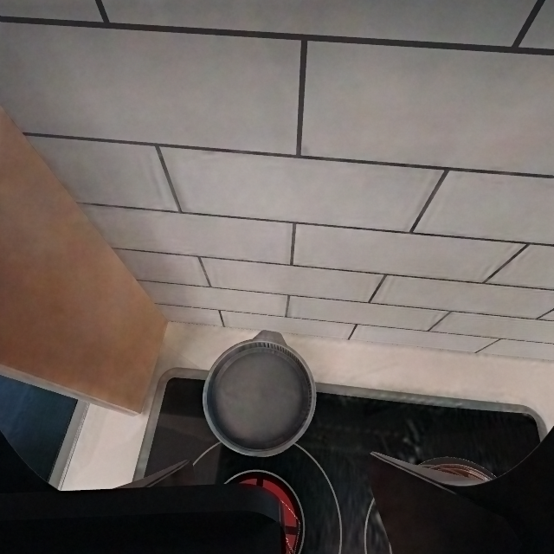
**Question:** What forward distance along the approach axis separates the fingertips from the spot at [306, 444] (millimetres)? Just the number.
**Answer:** 72

**Question:** Along the tool's pointing axis, how far past the tip is the spot at [0, 413] (millimetres)? Just the number.
**Answer:** 180

**Question:** How far to the left or right of where the gripper is pointing is the spot at [0, 413] (millimetres)?
**Answer:** left 277

**Question:** How far would my fingertips travel in a straight line to get to the spot at [155, 409] (millimetres)? Just the number.
**Answer:** 137

**Question:** Is the spot at [306, 444] to the gripper's left or to its right?
**Answer:** right

